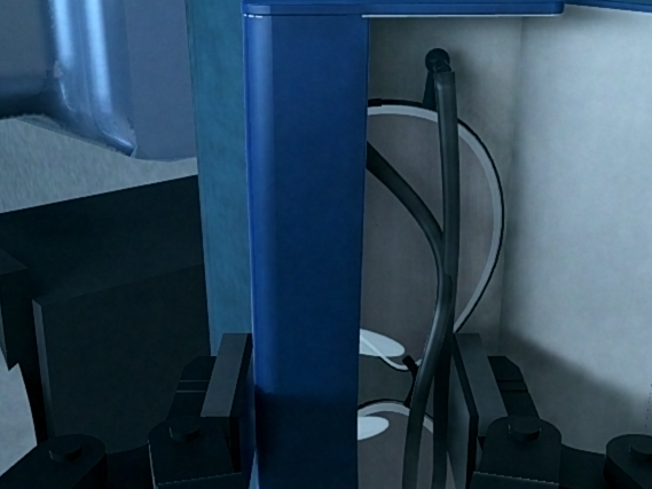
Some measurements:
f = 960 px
[INFO] measured depth of pixel (287, 373): 17.3 centimetres
[INFO] range to pixel (54, 14): 44.1 centimetres
[INFO] closer: pixel (191, 313) or pixel (626, 317): pixel (626, 317)
[INFO] depth to pixel (320, 400): 17.6 centimetres
[INFO] far object pixel (124, 204) vs pixel (104, 96): pixel (124, 204)
[INFO] pixel (287, 373)–pixel (104, 96) distance: 29.9 centimetres
